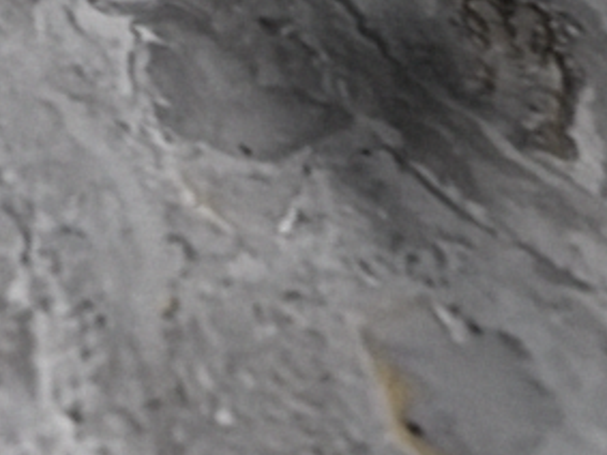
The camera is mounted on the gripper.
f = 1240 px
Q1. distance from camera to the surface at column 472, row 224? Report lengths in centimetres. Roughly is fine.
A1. 14 cm

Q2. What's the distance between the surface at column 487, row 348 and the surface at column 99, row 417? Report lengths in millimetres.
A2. 42 mm

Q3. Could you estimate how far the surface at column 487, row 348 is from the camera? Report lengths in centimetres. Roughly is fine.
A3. 13 cm

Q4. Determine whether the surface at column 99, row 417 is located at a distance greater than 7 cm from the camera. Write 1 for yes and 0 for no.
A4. 1

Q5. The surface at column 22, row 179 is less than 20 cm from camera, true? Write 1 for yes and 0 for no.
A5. 1

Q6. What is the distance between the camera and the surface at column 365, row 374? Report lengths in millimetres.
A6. 131 mm

